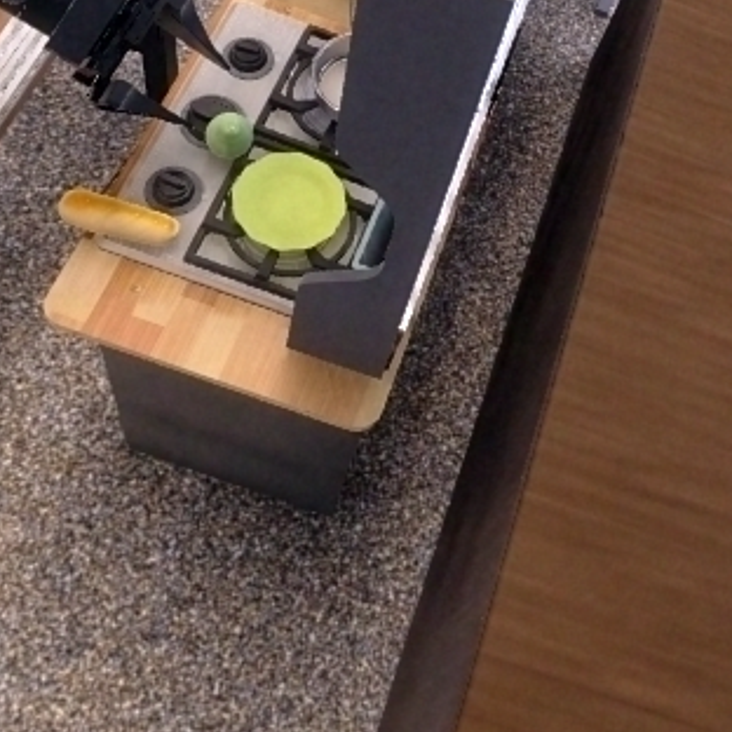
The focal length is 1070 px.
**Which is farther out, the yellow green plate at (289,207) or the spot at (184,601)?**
spot at (184,601)

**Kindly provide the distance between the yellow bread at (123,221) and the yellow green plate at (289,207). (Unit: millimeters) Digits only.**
136

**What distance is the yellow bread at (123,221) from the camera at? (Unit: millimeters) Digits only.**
940

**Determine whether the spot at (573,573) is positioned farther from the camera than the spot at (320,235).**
No.

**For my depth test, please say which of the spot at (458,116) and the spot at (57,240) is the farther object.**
spot at (57,240)

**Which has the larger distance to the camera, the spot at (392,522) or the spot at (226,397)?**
spot at (392,522)

